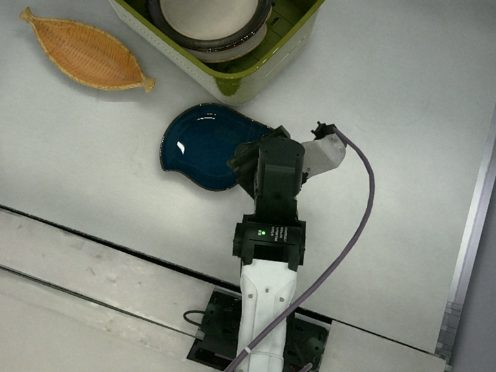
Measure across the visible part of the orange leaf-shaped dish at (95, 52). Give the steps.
Actual size ≈ 11.1 cm
Edge pixels: (72, 79), (98, 28)
Size in pixels = √((98 − 72)² + (79 − 28)²) = 57 px
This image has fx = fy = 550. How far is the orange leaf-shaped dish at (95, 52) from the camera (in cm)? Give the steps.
Distance = focal length × actual size / size in pixels = 550 × 11.1 / 57 = 107.1 cm
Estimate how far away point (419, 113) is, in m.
1.013
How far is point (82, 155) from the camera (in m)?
1.011
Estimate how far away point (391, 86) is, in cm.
102.9
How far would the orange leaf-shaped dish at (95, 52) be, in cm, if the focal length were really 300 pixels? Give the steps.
Distance = focal length × actual size / size in pixels = 300 × 11.1 / 57 = 58.4 cm
